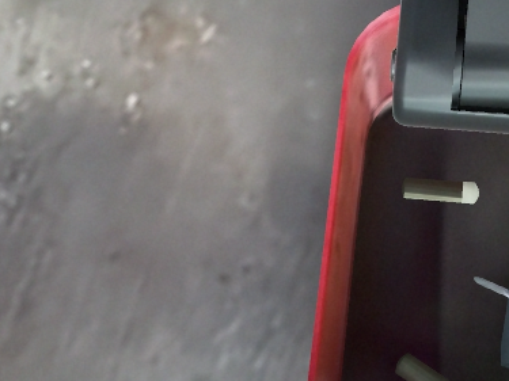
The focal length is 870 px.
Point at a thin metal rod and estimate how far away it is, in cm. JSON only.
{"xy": [501, 292], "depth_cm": 31.6}
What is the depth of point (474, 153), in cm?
34.5
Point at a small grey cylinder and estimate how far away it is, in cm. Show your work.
Pixel: (425, 191)
Opposite edges: (401, 187), (478, 193)
Span in pixels = sqrt((478 - 401)**2 + (193 - 187)**2) = 77 px
Physical span ~ 3.0 cm
Distance = focal length * physical span / span in pixels = 870 * 3.0 / 77 = 33.9 cm
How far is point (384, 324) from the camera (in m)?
0.321
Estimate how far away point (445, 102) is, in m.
0.117
